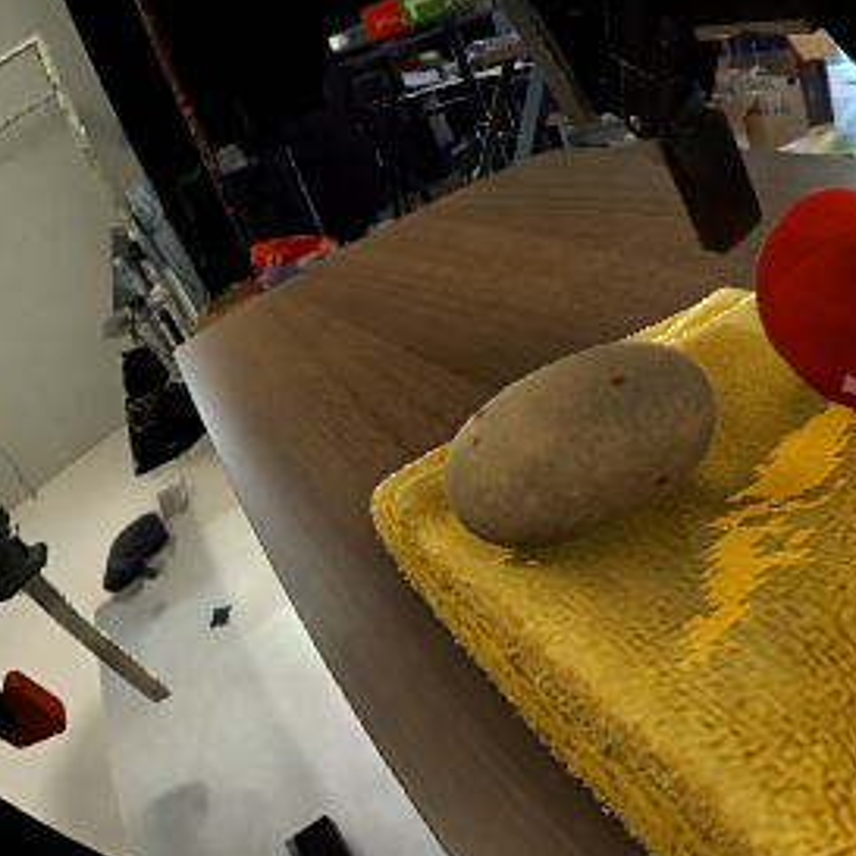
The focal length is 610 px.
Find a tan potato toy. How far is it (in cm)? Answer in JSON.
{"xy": [547, 434], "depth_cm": 11.2}
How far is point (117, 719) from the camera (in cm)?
113.2
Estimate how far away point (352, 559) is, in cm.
19.2
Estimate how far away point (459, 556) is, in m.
0.144
